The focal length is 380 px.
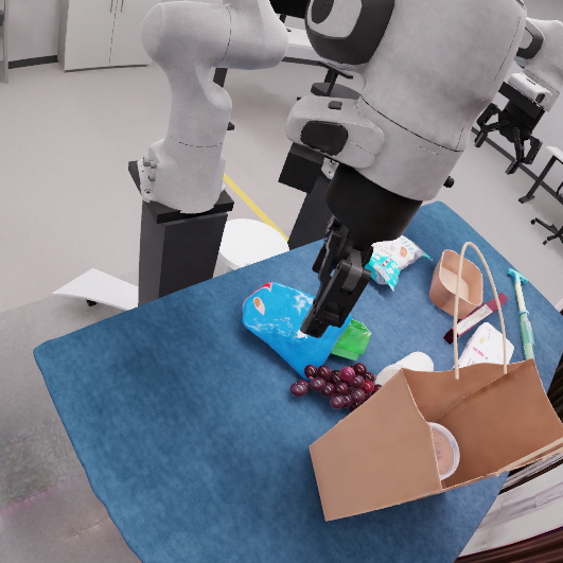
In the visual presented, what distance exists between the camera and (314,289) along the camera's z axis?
70.7 centimetres

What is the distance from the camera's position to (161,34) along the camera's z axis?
464mm

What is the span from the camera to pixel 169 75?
546 mm

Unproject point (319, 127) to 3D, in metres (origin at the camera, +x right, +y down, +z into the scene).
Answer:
(0.026, -0.105, 0.248)

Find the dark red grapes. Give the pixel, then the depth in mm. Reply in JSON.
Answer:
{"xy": [340, 385], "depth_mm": 535}

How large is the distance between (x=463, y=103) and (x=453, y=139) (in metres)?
0.027

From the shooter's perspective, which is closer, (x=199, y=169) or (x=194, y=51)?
(x=194, y=51)

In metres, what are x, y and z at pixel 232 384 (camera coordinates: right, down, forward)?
(-0.068, 0.145, 0.526)

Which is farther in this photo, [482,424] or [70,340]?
[70,340]

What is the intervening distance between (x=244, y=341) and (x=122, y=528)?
325mm

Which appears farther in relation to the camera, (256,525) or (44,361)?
(44,361)

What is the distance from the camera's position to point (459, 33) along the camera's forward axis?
0.586 feet

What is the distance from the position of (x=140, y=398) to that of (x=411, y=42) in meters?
0.486

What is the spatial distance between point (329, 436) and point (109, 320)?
353 mm

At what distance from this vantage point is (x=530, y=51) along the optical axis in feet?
1.729

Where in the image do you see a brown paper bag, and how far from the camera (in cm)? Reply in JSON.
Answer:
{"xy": [497, 426], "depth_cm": 41.7}

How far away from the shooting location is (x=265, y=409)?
51.4cm

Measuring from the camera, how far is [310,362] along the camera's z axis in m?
0.557

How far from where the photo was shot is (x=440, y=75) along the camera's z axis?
0.199 meters
